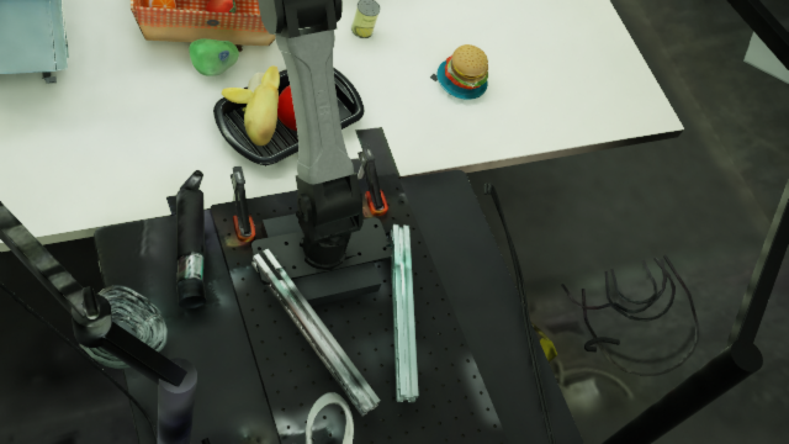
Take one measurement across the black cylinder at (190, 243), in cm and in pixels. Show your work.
Actual size ≈ 19.5 cm
Opposite edges: (189, 177), (191, 308)
Size in the image = √((191 − 189)² + (308 − 177)²) = 131 px
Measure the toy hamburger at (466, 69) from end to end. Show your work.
Actual size ≈ 8.0 cm
Opposite edges: (466, 44), (466, 88)
Size in the image = 88 − 44 = 44 px
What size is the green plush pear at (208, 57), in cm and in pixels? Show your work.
Actual size ≈ 8.0 cm
Opposite edges: (189, 55), (236, 60)
Size in the image = √((236 − 189)² + (60 − 55)²) = 47 px
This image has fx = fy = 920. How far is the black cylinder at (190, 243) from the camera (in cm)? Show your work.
Distance from the camera = focal length × actual size ÷ size in the image = 920 × 19.5 ÷ 131 = 136.9 cm
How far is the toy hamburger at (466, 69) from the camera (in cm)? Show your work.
Distance from the camera = focal length × actual size ÷ size in the image = 920 × 8.0 ÷ 44 = 167.3 cm
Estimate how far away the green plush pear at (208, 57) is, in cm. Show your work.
Distance from the camera = focal length × actual size ÷ size in the image = 920 × 8.0 ÷ 47 = 156.6 cm
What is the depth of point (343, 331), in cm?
130.9
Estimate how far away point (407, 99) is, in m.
1.67
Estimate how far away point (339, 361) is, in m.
1.25
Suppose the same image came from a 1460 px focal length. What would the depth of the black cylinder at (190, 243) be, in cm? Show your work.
Distance from the camera = focal length × actual size ÷ size in the image = 1460 × 19.5 ÷ 131 = 217.3 cm
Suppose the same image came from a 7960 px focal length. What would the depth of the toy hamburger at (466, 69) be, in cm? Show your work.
Distance from the camera = focal length × actual size ÷ size in the image = 7960 × 8.0 ÷ 44 = 1447.3 cm
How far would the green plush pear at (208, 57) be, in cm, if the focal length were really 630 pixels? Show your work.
Distance from the camera = focal length × actual size ÷ size in the image = 630 × 8.0 ÷ 47 = 107.2 cm
